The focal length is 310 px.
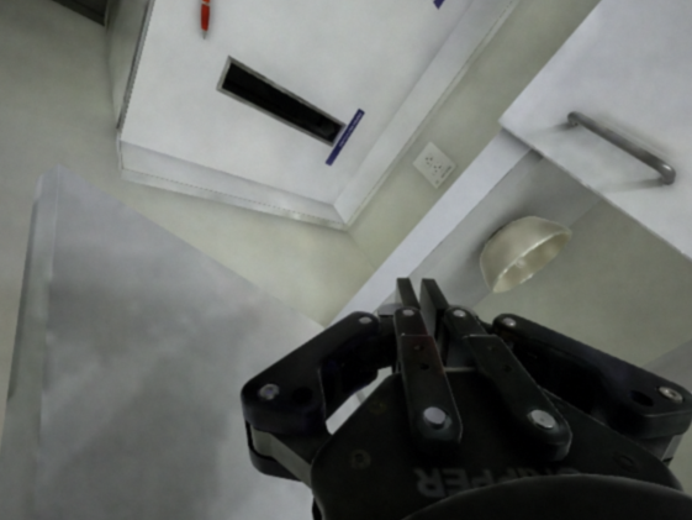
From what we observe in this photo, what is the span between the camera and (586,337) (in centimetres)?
54.3

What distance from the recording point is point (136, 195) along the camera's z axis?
1.956 feet

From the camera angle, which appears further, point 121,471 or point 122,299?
point 122,299

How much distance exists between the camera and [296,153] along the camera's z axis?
84.5 cm

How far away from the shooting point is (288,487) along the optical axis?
220mm

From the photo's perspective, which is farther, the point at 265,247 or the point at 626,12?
the point at 265,247

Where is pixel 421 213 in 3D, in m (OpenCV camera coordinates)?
(0.207, -0.126, 0.828)

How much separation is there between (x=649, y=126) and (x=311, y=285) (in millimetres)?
584

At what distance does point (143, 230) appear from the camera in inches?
10.04

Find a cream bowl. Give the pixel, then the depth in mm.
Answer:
(527,257), 476 mm

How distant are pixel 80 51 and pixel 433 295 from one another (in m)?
1.181

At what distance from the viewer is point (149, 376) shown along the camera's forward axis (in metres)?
0.176

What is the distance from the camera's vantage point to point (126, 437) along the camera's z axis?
14.4cm

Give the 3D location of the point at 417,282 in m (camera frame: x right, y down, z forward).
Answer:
(0.108, 0.033, 0.453)

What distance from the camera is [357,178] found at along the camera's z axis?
3.205ft

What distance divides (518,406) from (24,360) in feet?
0.631

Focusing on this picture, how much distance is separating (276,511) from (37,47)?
109.2cm

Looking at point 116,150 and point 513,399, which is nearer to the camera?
point 513,399
